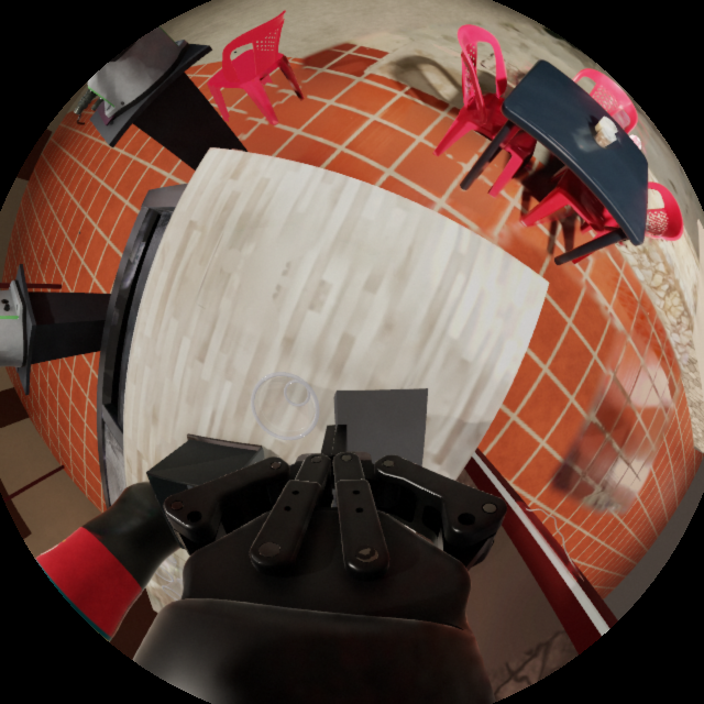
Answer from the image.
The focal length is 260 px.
The depth of the point at x=380, y=571 is 2 inches.
From the viewpoint of this photo, the point at x=284, y=483 is 4 inches away.
Relative to the camera, the point at x=188, y=433 sits at a depth of 9 inches.
Of the pair the point at x=356, y=642 and the point at x=481, y=524, the one farther out is the point at x=481, y=524.
Of the point at x=430, y=499 and the point at x=337, y=545, the more remote from the camera is the point at x=430, y=499.
